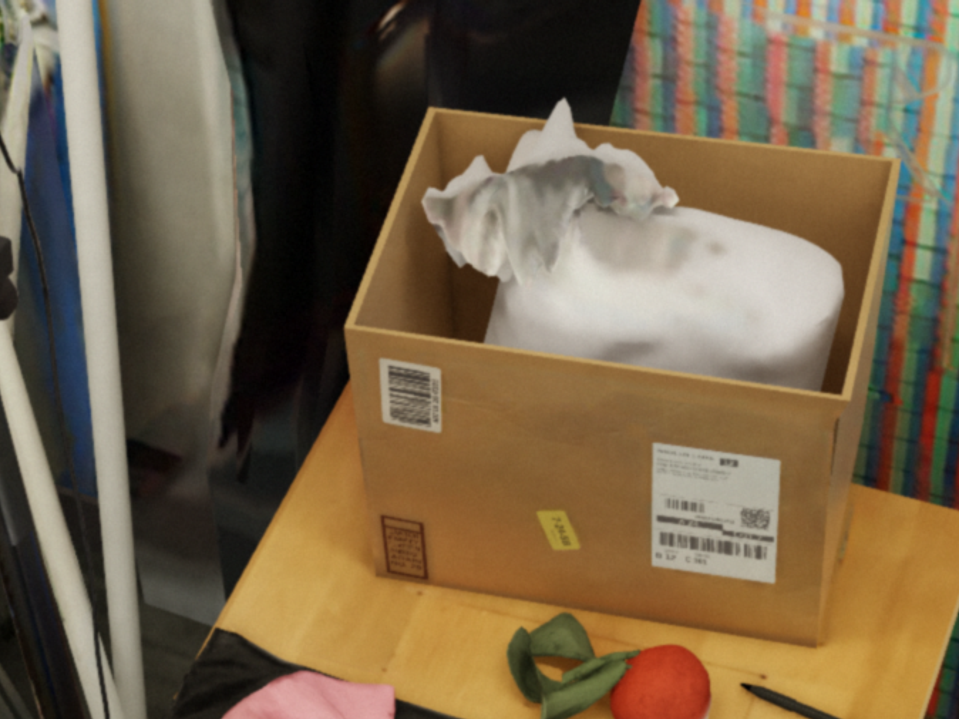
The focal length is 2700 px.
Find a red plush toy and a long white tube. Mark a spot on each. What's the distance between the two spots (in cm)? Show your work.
Red plush toy: at (663, 701), depth ≈ 215.8 cm
Long white tube: at (108, 387), depth ≈ 268.4 cm
Offset across the image ≈ 60.2 cm
Depth offset = 268.4 - 215.8 = 52.6 cm
Straight-line distance = √(offset across the image² + depth offset²) = √(60.2² + 52.6²) = 79.9 cm
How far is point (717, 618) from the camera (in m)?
2.255
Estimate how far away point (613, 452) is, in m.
2.118
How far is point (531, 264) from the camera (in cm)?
206.8
